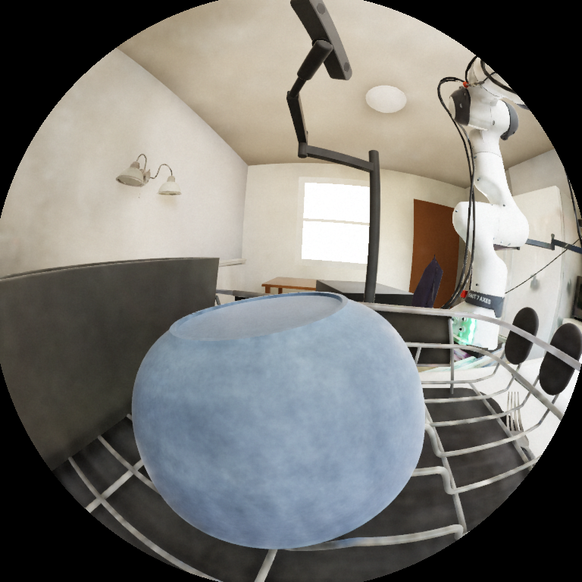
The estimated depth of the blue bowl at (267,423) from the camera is 41 millimetres.
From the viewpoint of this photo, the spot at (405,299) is 935 millimetres away.
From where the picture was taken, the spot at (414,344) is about 169 millimetres away.
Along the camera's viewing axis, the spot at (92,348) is 75 millimetres out.
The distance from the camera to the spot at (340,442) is 40 millimetres.
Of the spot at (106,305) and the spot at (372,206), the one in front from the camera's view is the spot at (106,305).
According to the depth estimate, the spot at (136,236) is 1082 millimetres from the camera.
